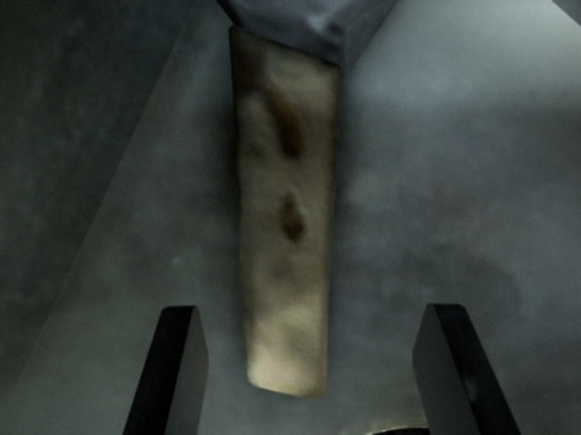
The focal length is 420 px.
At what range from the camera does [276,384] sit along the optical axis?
0.164 metres

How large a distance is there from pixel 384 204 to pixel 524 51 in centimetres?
5.8

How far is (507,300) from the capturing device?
0.162 metres

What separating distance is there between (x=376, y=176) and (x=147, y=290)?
9.3 centimetres

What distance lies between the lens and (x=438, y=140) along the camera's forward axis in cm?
12.8

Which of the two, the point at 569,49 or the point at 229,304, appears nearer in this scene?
the point at 569,49

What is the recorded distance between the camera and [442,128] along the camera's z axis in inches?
4.96

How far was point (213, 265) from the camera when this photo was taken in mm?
153

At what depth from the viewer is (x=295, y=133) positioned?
0.114 meters

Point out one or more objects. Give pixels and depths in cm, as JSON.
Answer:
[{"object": "utensil", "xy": [272, 101], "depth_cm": 11.0}]

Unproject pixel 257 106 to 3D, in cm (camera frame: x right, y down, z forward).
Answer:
(-0.9, -2.9, 11.0)

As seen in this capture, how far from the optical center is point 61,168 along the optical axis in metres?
0.128

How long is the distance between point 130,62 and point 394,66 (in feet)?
0.236

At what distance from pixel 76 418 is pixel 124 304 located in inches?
3.14

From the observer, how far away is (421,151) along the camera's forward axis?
130 millimetres

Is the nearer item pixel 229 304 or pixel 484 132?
pixel 484 132

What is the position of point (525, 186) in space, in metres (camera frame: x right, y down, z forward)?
(0.075, -0.010, 0.136)

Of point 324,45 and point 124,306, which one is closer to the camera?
point 324,45
